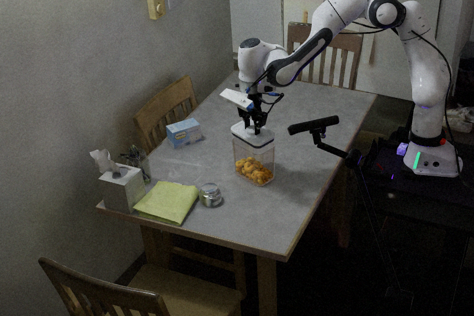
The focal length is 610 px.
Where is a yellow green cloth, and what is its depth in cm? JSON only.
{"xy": [175, 204], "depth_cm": 221.2}
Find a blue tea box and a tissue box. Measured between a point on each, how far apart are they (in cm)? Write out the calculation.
Blue tea box: at (186, 136), depth ≈ 254.8 cm
Tissue box: at (126, 178), depth ≈ 216.5 cm
Offset across the image ≈ 24.5 cm
Depth offset = 254.8 − 216.5 = 38.3 cm
Distance = √(offset across the image² + depth offset²) = √(24.5² + 38.3²) = 45.5 cm
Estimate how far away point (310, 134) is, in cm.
263.3
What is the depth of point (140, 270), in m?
2.416
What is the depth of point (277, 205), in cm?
224.6
